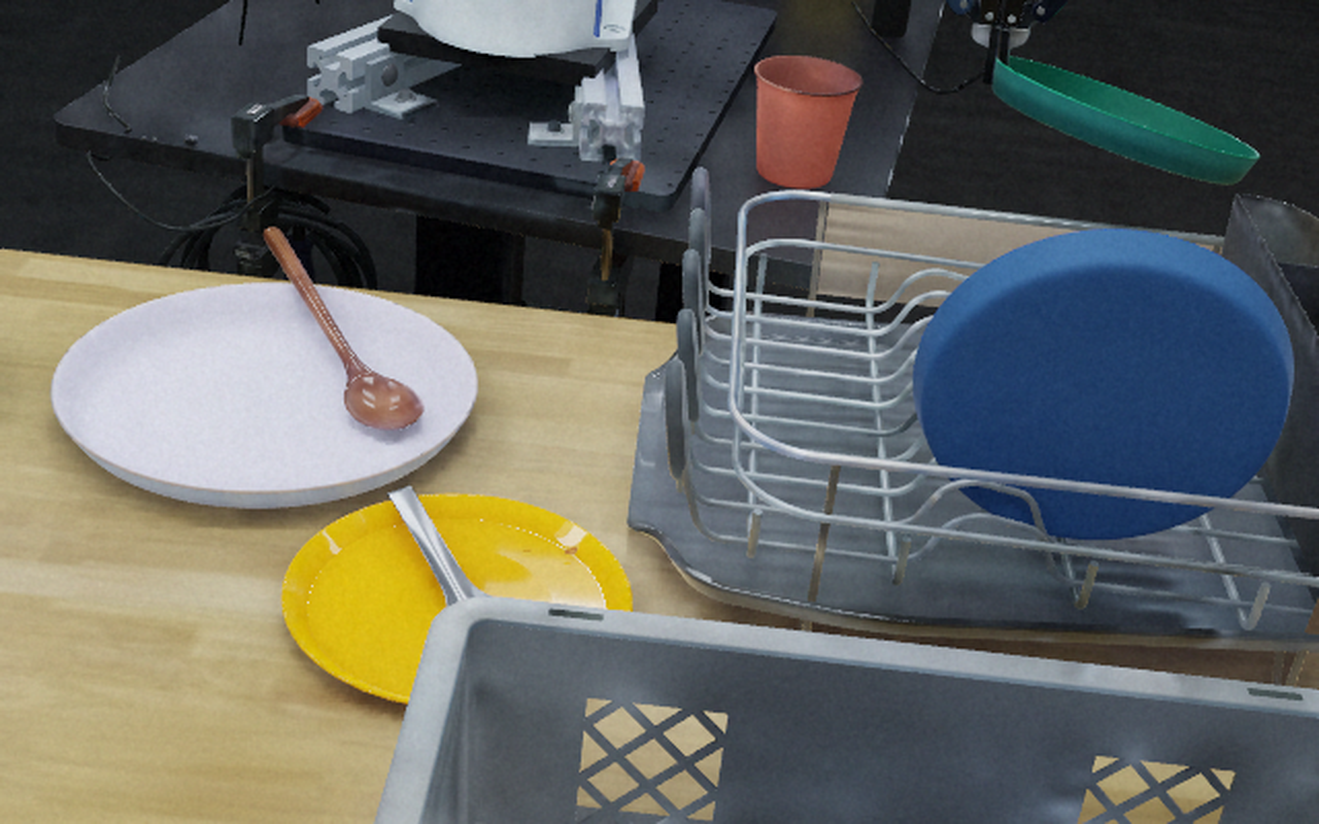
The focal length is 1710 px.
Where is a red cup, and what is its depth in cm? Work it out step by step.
Position in the image: (813, 128)
Opposite edges: (808, 56), (808, 189)
Size in the image = 189 - 56 = 133 px
Actual size ≈ 10.3 cm
Distance = focal length × actual size / size in the image = 1710 × 10.3 / 133 = 132.4 cm
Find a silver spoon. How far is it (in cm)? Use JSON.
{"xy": [409, 505], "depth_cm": 91.1}
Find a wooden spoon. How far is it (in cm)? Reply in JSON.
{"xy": [378, 400], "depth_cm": 103.2}
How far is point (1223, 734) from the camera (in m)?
0.689
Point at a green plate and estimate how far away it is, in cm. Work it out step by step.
Position in the image: (1184, 151)
Opposite edges: (993, 74), (1248, 170)
Size in the image = √((1248 - 993)² + (170 - 74)²) = 272 px
Actual size ≈ 17.4 cm
Distance = focal length × actual size / size in the image = 1710 × 17.4 / 272 = 109.4 cm
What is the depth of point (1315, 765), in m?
0.693
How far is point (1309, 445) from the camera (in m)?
0.885
